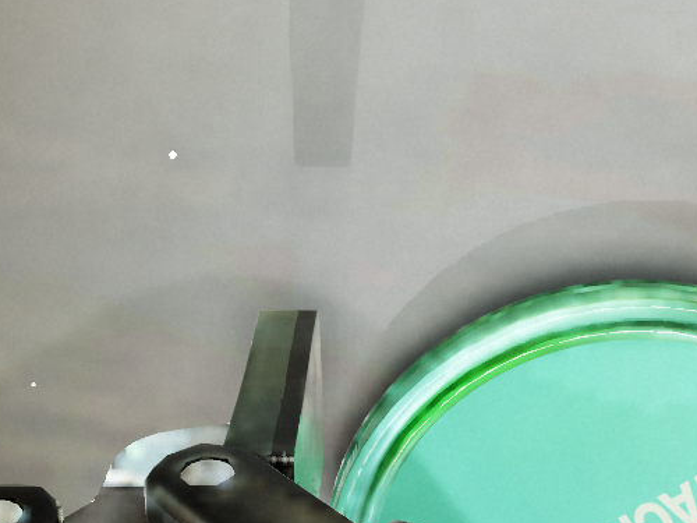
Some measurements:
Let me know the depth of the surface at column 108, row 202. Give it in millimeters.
roughly 169 millimeters
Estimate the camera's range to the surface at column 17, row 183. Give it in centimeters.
roughly 16.8 centimeters
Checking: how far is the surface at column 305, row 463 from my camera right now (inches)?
roughly 5.3 inches
